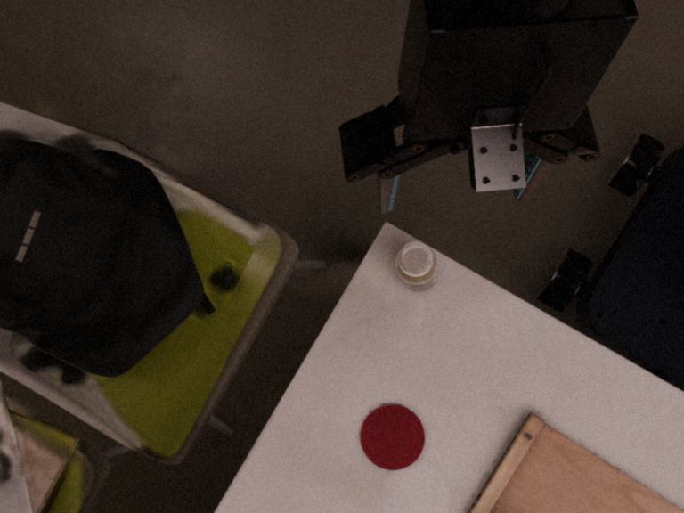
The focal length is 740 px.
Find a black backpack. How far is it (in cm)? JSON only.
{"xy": [93, 301], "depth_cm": 127.2}
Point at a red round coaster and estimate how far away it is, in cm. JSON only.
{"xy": [393, 429], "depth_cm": 105.3}
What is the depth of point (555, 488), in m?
1.02
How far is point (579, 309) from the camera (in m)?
1.64
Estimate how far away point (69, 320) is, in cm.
128.9
